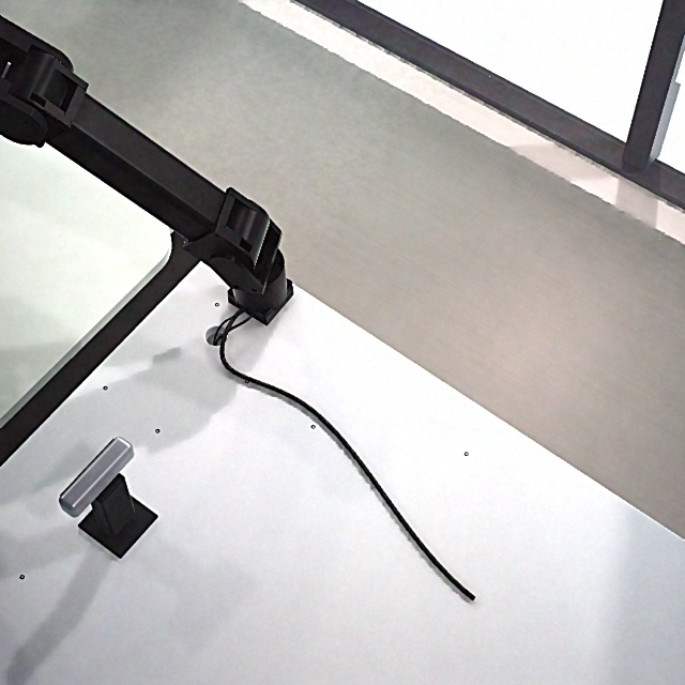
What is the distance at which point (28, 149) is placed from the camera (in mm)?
1836

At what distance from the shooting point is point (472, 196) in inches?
104.11

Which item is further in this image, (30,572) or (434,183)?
(434,183)

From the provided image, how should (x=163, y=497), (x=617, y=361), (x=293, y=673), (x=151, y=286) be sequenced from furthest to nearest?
1. (x=617, y=361)
2. (x=151, y=286)
3. (x=163, y=497)
4. (x=293, y=673)

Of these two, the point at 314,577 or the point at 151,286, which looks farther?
the point at 151,286

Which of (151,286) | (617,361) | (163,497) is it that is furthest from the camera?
(617,361)

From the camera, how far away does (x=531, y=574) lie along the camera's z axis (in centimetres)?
148.0

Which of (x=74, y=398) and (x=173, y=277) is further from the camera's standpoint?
(x=173, y=277)

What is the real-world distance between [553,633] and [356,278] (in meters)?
1.19

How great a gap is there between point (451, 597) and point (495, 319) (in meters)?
1.10

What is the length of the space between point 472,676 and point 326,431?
306 mm

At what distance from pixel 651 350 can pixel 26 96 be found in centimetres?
139.6

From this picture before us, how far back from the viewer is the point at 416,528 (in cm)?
150.5

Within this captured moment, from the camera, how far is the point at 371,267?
2.57 meters

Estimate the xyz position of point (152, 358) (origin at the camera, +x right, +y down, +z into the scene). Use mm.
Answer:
(-211, 17, 1606)

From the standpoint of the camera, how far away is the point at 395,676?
1425 millimetres

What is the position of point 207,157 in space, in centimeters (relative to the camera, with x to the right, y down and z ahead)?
(-25.2, -34.3, 269.3)

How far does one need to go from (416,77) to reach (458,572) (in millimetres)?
1505

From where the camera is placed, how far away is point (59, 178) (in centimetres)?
181.3

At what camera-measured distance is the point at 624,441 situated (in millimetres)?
2391

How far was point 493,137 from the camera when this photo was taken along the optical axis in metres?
2.71

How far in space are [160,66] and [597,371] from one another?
1040 mm

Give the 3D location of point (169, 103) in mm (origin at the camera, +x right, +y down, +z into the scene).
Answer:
(-329, -456, 2759)
